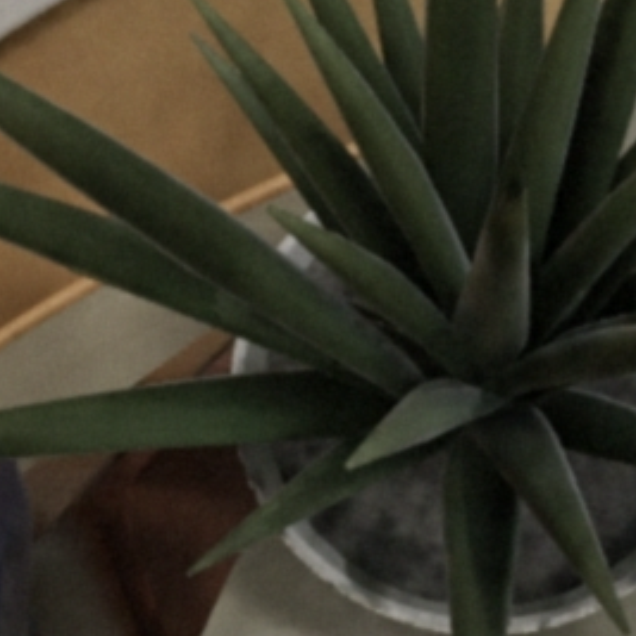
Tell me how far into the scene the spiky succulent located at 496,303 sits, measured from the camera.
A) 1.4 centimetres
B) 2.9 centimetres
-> B) 2.9 centimetres
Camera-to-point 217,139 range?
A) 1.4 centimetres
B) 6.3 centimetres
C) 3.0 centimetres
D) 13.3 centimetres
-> D) 13.3 centimetres
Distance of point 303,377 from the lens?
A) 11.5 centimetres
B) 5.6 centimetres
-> B) 5.6 centimetres
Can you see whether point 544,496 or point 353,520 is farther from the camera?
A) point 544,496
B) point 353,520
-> B) point 353,520
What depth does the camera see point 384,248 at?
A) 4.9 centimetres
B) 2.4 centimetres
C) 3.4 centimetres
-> A) 4.9 centimetres
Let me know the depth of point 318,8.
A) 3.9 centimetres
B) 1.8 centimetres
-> A) 3.9 centimetres
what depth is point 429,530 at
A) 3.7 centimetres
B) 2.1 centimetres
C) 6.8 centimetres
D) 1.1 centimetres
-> C) 6.8 centimetres
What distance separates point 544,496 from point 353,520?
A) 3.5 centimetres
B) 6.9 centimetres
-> A) 3.5 centimetres
